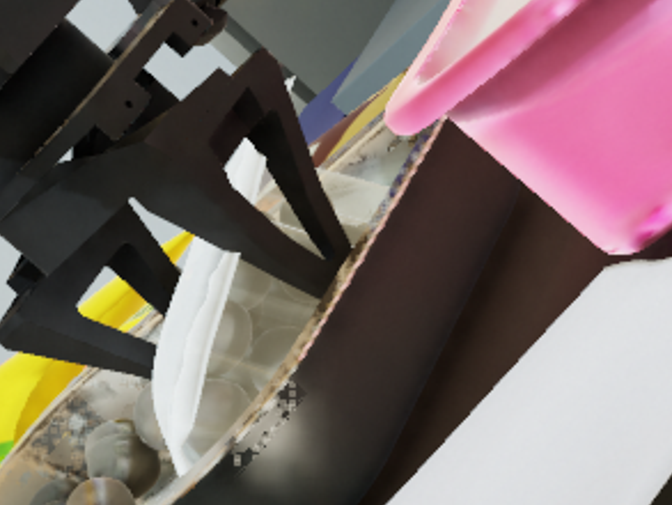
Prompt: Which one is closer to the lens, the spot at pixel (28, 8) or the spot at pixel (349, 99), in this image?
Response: the spot at pixel (28, 8)

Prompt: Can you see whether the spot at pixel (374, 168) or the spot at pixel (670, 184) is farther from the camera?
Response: the spot at pixel (374, 168)

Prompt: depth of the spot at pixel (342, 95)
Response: approximately 187.8 cm

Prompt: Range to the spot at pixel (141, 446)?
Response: approximately 76.3 cm

